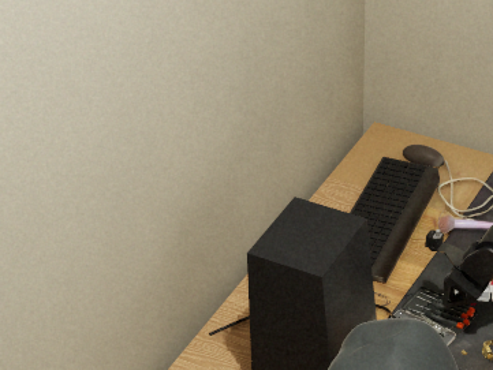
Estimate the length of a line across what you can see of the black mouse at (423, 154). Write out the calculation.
Actual size ≈ 9.2 cm
Edges: (402, 150), (444, 159)
Size in the image = √((444 − 402)² + (159 − 150)²) = 43 px
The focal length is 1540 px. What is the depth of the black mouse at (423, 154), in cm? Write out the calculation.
Depth = focal length × actual size ÷ size in the image = 1540 × 9.2 ÷ 43 = 329.5 cm
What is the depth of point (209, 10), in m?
2.576
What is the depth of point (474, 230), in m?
3.061
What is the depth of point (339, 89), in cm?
320.5
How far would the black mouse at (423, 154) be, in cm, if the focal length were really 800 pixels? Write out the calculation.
Depth = focal length × actual size ÷ size in the image = 800 × 9.2 ÷ 43 = 171.2 cm
